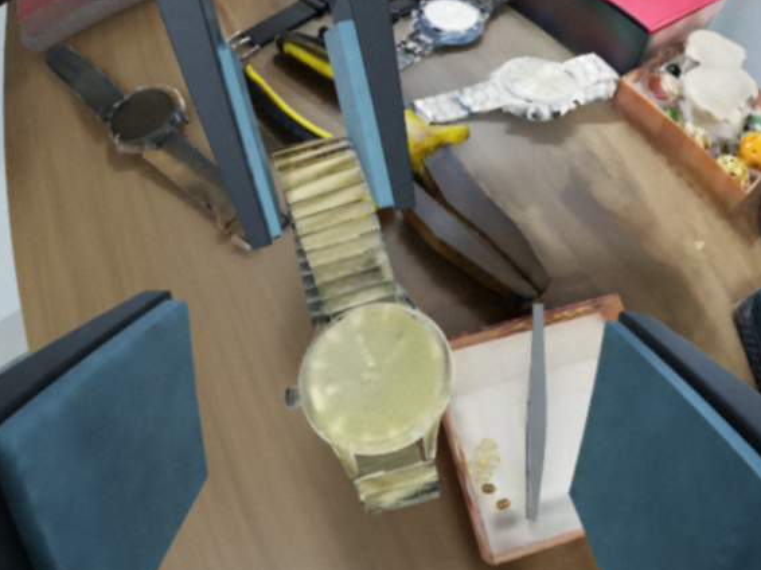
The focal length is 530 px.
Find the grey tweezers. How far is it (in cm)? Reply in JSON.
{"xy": [531, 453], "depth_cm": 19.8}
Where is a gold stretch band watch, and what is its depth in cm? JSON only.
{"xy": [398, 398], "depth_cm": 11.4}
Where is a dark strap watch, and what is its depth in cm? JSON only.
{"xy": [143, 132], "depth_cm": 24.6}
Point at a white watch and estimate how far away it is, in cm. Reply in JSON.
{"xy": [518, 90], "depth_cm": 24.5}
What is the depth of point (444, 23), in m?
0.268
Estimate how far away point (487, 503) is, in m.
0.204
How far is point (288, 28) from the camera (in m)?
0.280
